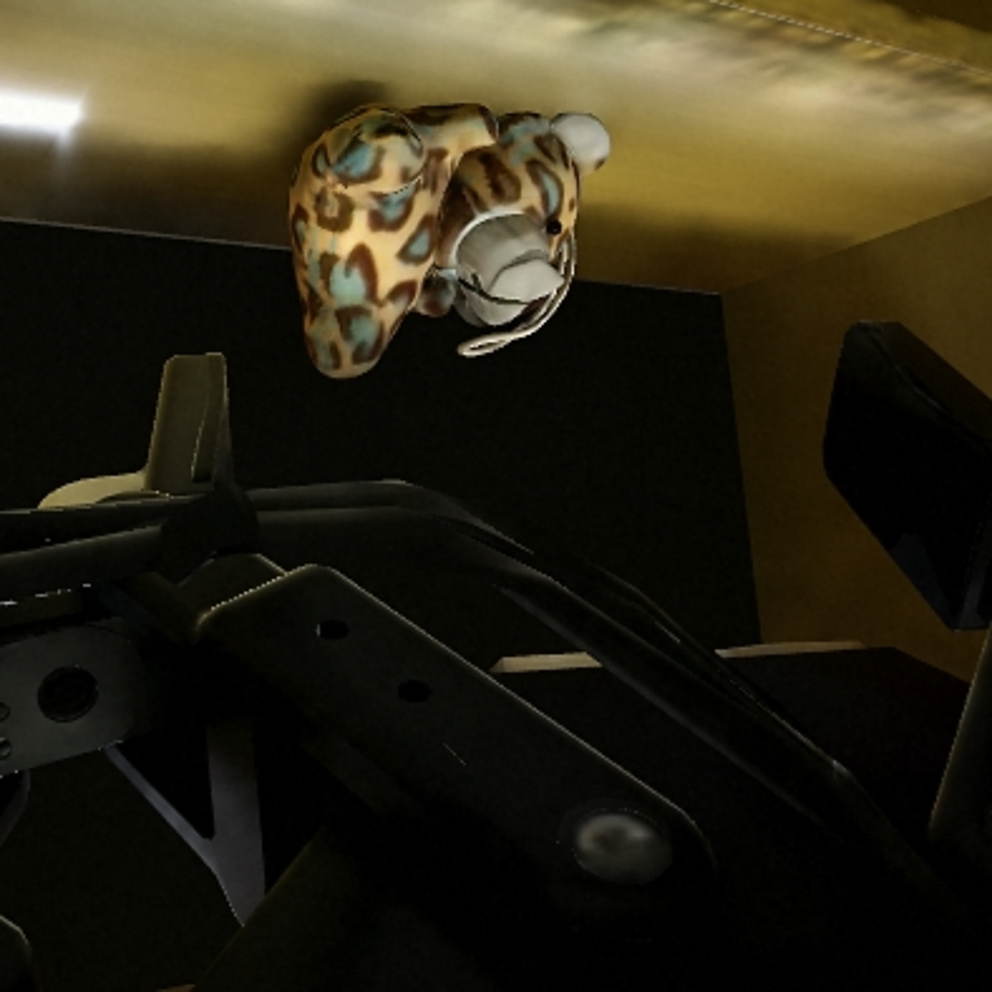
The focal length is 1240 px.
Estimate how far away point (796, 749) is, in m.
0.069
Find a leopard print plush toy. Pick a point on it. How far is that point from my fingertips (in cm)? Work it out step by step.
Where the fingertips would meet: at (519, 363), depth: about 16.9 cm
Leopard print plush toy: at (371, 263), depth: about 23.1 cm
Ahead = object depth - fingertip depth = 23.1 - 16.9 = 6.2 cm
Right of the fingertips: about -1.8 cm
Down from the fingertips: about -2.3 cm
Distance = sqrt(ahead^2 + right^2 + down^2) = sqrt(6.2^2 + (-1.8)^2 + (-2.3)^2) = 6.9 cm
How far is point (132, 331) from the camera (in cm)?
28.5
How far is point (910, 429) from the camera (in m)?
0.141
